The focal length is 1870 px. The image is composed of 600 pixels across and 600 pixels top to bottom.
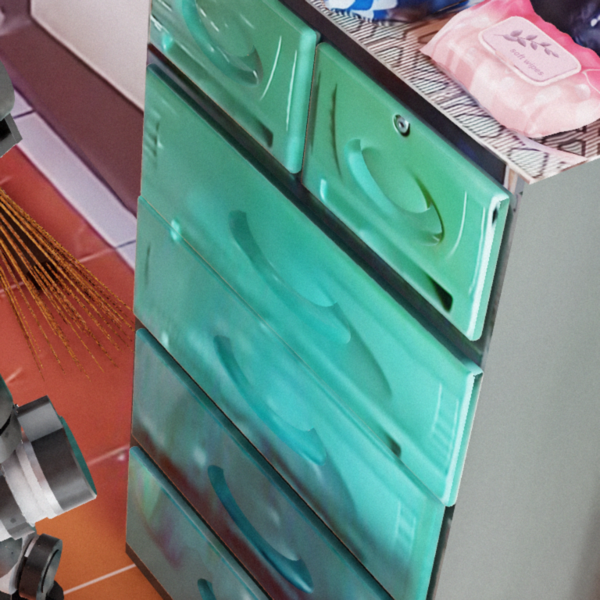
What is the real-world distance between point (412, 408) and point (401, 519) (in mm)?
159

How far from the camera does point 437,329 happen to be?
6.059ft

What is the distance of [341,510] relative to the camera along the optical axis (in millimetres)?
2117

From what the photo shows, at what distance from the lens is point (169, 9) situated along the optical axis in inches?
80.62

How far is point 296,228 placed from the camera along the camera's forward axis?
198.4cm

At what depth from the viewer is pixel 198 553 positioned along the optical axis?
97.96 inches

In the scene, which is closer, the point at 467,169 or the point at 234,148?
the point at 467,169

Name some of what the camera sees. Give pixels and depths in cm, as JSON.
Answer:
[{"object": "pink wipes pack", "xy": [525, 58], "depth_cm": 169.9}, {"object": "broom", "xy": [18, 233], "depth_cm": 315.5}]

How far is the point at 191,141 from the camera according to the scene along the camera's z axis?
6.927ft

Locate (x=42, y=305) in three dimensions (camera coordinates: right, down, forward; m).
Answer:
(-0.423, 0.008, 3.072)

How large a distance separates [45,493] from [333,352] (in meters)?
0.592

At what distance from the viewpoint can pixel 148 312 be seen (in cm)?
235.9

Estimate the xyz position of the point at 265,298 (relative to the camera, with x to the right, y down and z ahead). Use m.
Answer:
(-0.039, -0.002, 2.093)

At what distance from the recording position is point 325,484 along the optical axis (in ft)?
6.979

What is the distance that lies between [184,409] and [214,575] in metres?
0.248

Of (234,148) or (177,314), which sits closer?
(234,148)

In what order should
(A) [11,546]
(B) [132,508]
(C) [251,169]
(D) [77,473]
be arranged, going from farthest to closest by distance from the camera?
(B) [132,508]
(C) [251,169]
(A) [11,546]
(D) [77,473]
